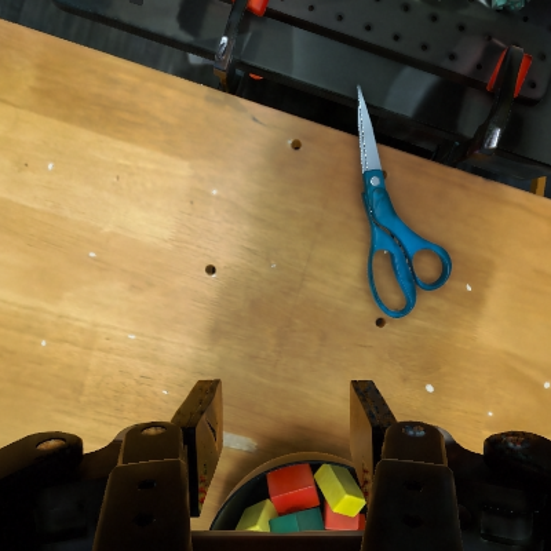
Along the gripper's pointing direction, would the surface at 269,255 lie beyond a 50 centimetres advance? no
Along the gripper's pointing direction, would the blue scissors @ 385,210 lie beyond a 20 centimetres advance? yes
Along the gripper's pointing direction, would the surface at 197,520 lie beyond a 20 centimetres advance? yes
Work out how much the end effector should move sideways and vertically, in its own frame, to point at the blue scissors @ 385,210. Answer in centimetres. The gripper should go 8.5 centimetres right and 7.2 centimetres up.
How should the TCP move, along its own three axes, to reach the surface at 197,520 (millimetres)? The fingertips will meet the surface at 197,520 after a gripper-frame move of 83 millimetres left, 208 millimetres down and 278 millimetres forward.
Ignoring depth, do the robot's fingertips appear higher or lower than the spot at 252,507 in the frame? The robot's fingertips are higher in the frame.
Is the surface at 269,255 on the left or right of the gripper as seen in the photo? Looks like left.
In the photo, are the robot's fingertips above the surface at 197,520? Yes.
